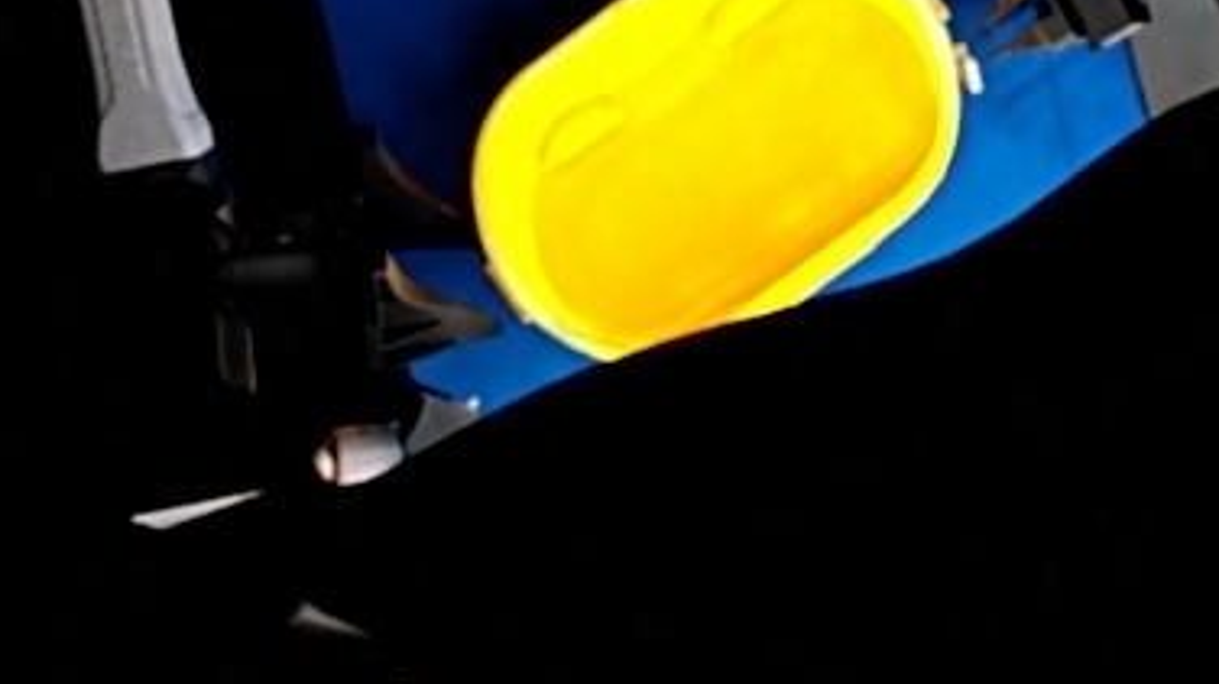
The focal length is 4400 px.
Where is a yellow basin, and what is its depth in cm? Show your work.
Pixel: (662, 218)
Opposite edges: (612, 1), (821, 281)
Size in pixels = √((821 - 612)² + (281 - 1)²) = 349 px
True size ≈ 21.5 cm
Distance = focal length · true size / size in pixels = 4400 · 21.5 / 349 = 271.1 cm
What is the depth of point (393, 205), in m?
2.735
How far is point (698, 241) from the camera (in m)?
2.774
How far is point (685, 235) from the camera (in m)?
2.777
